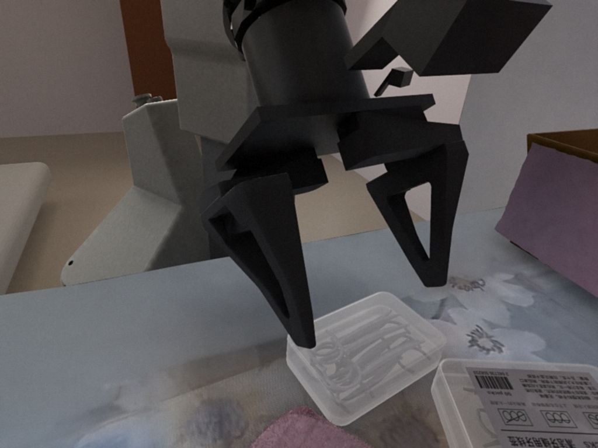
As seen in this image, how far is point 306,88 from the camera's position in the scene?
169 mm

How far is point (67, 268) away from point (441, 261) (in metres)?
0.747

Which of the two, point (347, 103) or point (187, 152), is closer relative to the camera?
point (347, 103)

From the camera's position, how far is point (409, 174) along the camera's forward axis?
0.213 meters

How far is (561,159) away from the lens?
278 millimetres

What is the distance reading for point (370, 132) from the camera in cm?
16.8

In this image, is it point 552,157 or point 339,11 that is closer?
point 339,11

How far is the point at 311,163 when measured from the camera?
0.669ft

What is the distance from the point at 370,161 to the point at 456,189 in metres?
0.056

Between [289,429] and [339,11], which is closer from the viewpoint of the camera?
[289,429]

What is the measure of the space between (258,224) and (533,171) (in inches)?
10.48

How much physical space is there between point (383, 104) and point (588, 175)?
18.9 centimetres

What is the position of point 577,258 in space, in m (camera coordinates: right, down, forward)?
(0.206, 0.026, 0.273)

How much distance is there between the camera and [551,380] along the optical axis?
0.184 m

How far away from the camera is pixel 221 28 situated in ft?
1.468

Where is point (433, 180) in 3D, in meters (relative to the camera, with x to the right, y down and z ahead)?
(0.073, -0.024, 0.200)

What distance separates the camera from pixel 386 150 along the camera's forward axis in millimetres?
171

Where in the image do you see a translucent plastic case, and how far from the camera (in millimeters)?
(404, 345), 200 millimeters
